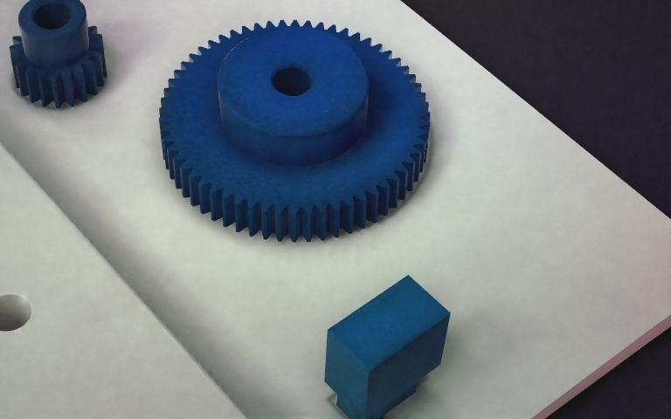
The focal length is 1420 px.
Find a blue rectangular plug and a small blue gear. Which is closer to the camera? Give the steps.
Blue rectangular plug: at (367, 347), depth ≈ 26.5 cm
Small blue gear: at (49, 60), depth ≈ 33.0 cm
Comparison: 26.5 < 33.0
Closer: blue rectangular plug
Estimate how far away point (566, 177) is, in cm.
32.9
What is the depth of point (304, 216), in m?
0.309
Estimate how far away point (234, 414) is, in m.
0.269
